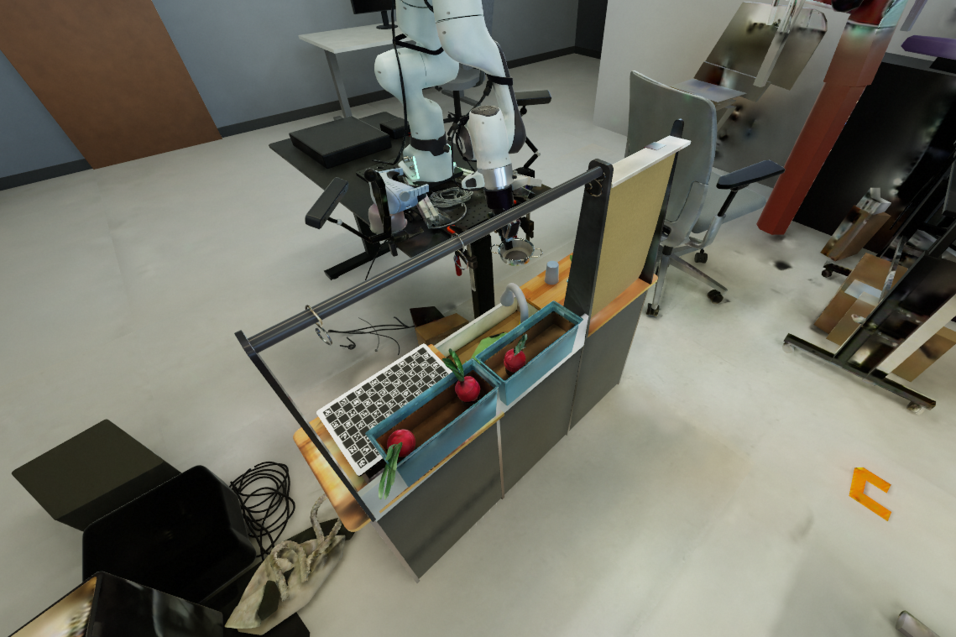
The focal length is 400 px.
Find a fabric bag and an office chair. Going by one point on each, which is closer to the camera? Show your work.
Fabric bag: at (321, 548), depth: about 120.1 cm
Office chair: at (658, 102), depth: about 144.2 cm
Compare the depths: 120.1 < 144.2
Closer to the camera: fabric bag
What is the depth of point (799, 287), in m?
2.15
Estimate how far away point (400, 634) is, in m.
1.10
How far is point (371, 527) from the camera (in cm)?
130.0
